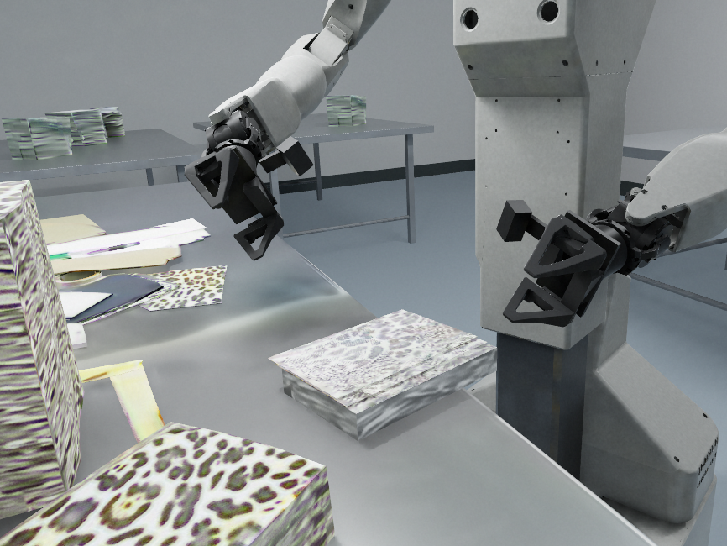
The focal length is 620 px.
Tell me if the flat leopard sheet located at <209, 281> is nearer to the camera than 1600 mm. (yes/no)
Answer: yes
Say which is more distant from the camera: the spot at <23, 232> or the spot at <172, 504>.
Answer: spot at <23, 232>
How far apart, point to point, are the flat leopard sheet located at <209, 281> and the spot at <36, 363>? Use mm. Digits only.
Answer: 559
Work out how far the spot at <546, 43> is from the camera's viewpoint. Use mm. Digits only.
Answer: 806
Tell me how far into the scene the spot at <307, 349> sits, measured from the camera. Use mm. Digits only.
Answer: 684
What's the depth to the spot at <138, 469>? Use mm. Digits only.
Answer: 439
